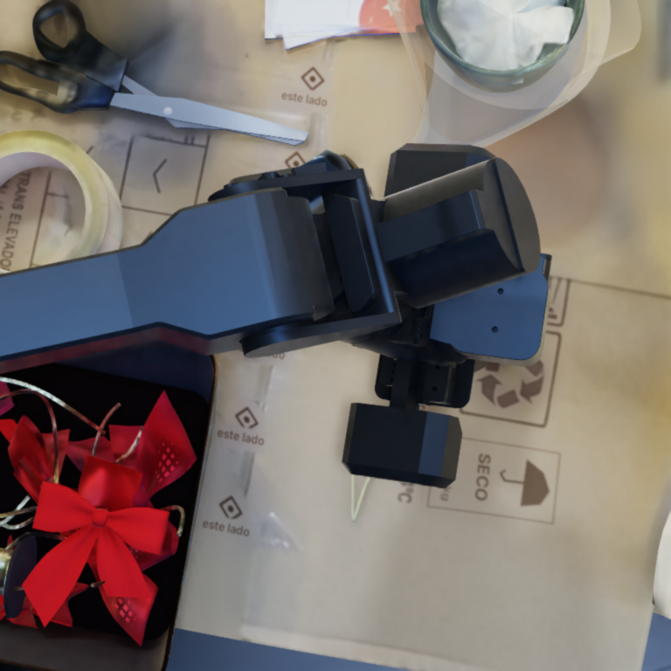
I want to know how far the spot at pixel column 144, row 161 is from the camera. Give it in millimetres. Maybe 1053 millimetres.
What's the range from the camera to the white card @ column 298, row 38 in millimetres? Estimated at 1047 millimetres.
Compute the depth of the clear tape roll @ column 103, row 216 in camera coordinates. Give it in millimetres. Maybe 1006 millimetres.
How far back from the lens is the scissors @ column 97, row 68 in millimetres? About 1054 millimetres.
At what distance from the camera does the red ribbon bow @ column 78, row 512 appear in millimetres? About 961 millimetres.
Using depth, how far is the white card @ column 298, row 38 from the red ribbon bow @ column 78, row 512 in millimetres? Best guess: 333 millimetres.
